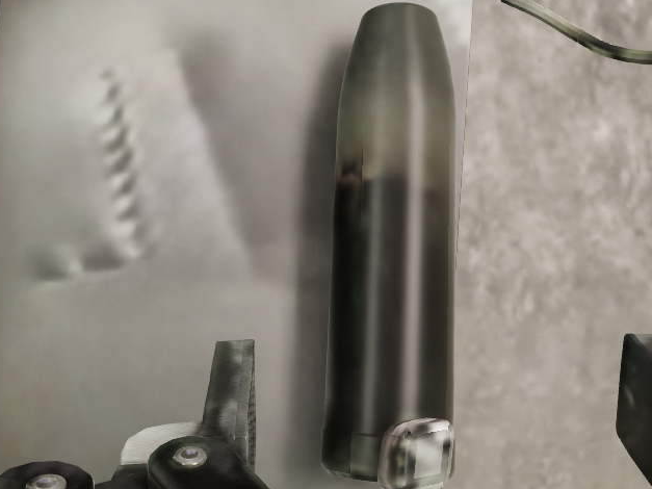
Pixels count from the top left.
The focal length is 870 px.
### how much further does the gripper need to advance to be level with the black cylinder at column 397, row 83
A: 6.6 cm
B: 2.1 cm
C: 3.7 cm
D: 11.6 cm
D

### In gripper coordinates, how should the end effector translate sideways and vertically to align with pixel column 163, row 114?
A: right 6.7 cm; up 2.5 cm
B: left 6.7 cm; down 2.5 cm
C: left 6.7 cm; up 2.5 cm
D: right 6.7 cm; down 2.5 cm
C

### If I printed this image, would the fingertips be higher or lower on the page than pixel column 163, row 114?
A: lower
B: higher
A

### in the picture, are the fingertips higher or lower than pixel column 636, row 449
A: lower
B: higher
B

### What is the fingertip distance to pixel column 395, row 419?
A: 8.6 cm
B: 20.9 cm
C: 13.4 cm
A

